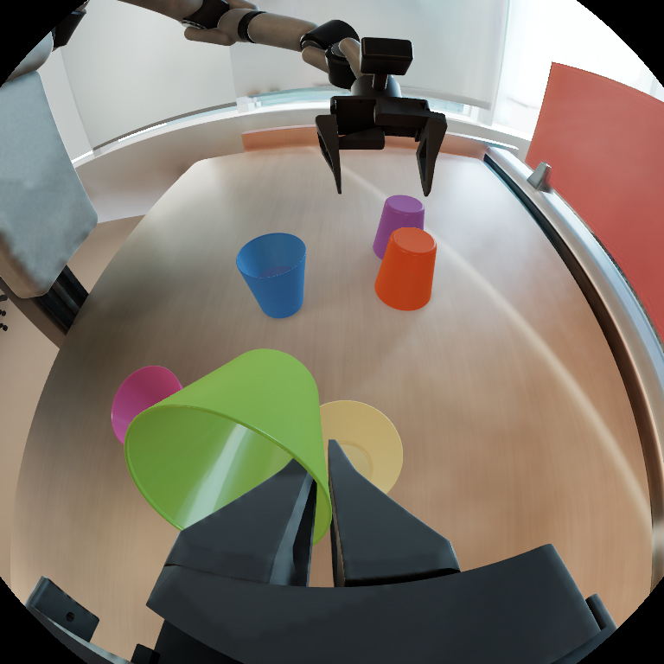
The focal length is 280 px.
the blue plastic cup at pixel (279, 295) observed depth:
304 mm
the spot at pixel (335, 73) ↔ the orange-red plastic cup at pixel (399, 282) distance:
275 mm
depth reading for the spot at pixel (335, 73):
240 mm
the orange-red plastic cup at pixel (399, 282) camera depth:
323 mm
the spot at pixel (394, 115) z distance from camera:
213 mm
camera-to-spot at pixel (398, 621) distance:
24 mm
